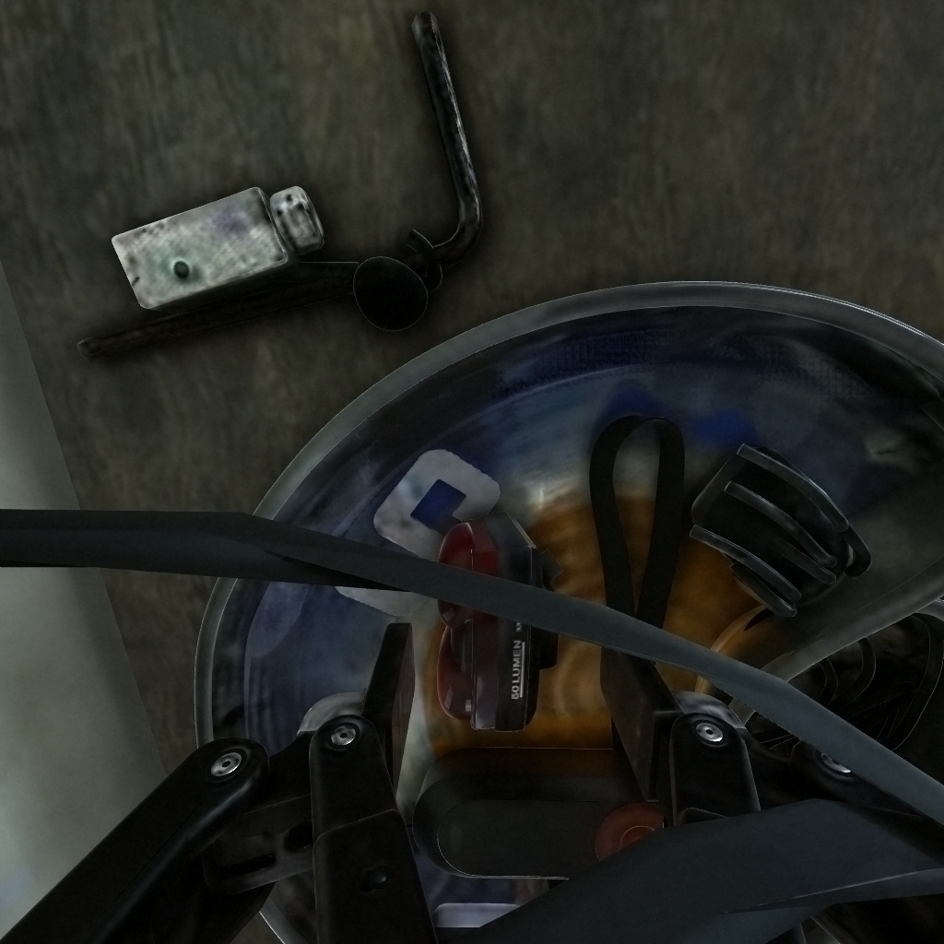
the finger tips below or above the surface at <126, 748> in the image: Above.
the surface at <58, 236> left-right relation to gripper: Left.
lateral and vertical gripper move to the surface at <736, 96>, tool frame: Right 7.4 cm, up 16.3 cm.
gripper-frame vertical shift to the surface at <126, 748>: Down 7.7 cm.
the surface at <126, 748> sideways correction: Left 15.6 cm.
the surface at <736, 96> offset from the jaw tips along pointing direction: 4.8 cm.
